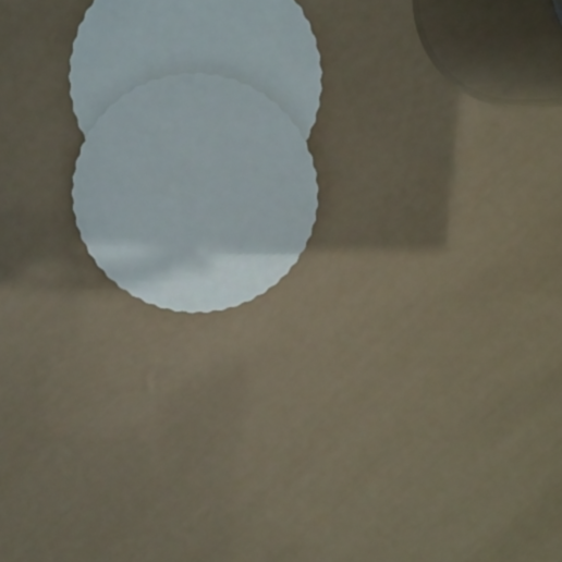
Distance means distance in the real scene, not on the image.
The vector from the spot at (218,178) to the spot at (300,187) has a length of 0.027 m.
The distance between the lens and the spot at (142,292) is 0.229 m.
The spot at (100,40) is at a depth of 0.204 m.
The segment joining the spot at (272,1) and the spot at (100,40) has a length of 0.055 m.
